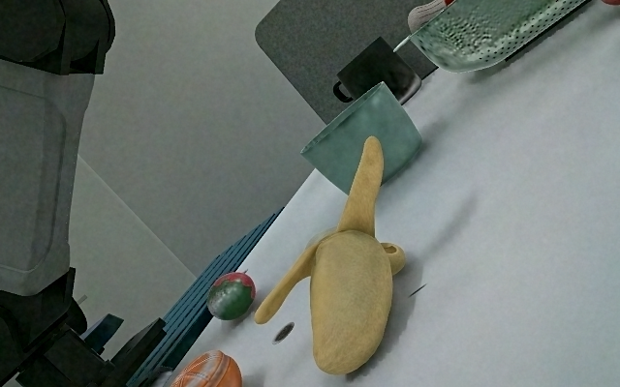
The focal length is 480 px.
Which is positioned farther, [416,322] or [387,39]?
[387,39]

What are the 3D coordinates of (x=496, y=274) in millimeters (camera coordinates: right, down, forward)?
(88, 38, 229)

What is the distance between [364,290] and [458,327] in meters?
0.052

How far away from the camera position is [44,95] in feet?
1.220

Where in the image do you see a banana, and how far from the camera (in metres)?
[349, 327], 0.238 metres

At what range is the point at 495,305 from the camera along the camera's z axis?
0.210 meters

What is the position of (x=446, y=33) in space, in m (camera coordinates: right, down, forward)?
(0.155, -0.183, 0.553)

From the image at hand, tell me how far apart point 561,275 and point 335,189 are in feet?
1.688

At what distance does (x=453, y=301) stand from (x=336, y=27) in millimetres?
871

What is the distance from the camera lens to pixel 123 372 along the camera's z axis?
0.480 meters

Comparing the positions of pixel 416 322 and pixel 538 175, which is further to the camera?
pixel 538 175

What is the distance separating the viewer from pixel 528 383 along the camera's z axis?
163mm

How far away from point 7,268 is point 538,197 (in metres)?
0.415

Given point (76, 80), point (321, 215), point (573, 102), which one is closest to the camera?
point (573, 102)

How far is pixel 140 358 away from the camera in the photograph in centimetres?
50.2

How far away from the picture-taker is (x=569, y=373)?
15.4 centimetres

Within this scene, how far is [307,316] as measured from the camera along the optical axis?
36.3cm

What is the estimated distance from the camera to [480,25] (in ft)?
1.745
